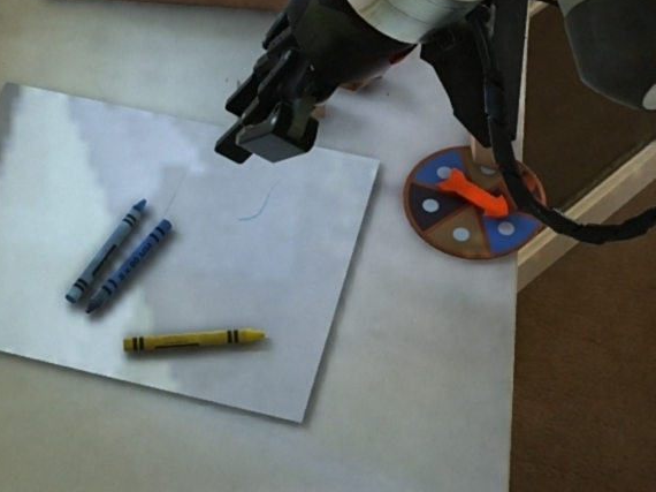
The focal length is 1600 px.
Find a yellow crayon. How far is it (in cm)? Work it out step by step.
Pixel: (137, 346)
Opposite edges: (123, 344), (264, 334)
Apparent size = sqrt((264 - 123)^2 + (344 - 334)^2) = 141 px
True size: about 9.0 cm
Depth = focal length * true size / apparent size = 1600 * 9.0 / 141 = 102.1 cm
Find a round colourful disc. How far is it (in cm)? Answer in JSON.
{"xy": [478, 205], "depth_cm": 108.6}
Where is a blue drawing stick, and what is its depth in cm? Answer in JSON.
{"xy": [116, 278], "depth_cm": 104.5}
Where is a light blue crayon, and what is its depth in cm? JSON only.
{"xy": [123, 229], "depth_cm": 107.1}
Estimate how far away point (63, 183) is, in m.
1.105
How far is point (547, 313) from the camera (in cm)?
234.0
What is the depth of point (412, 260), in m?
1.066
